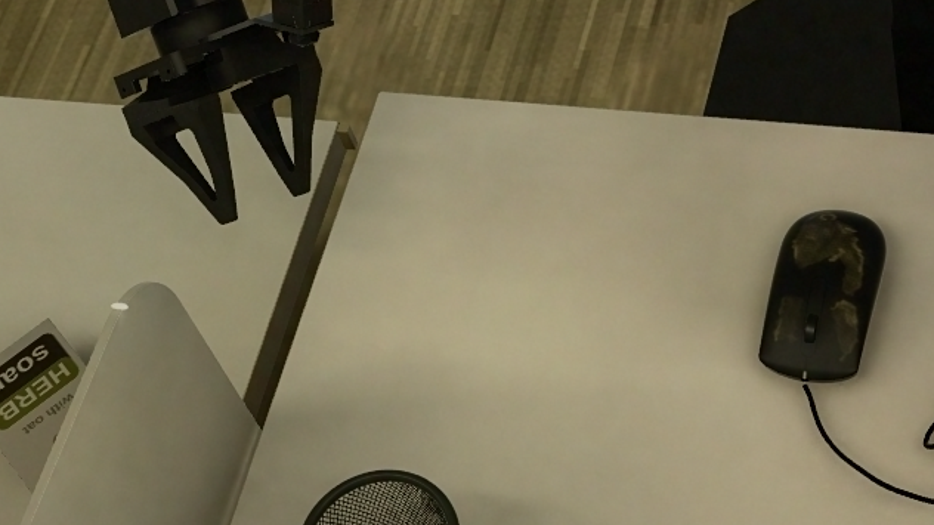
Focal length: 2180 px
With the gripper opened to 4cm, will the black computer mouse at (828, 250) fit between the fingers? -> no
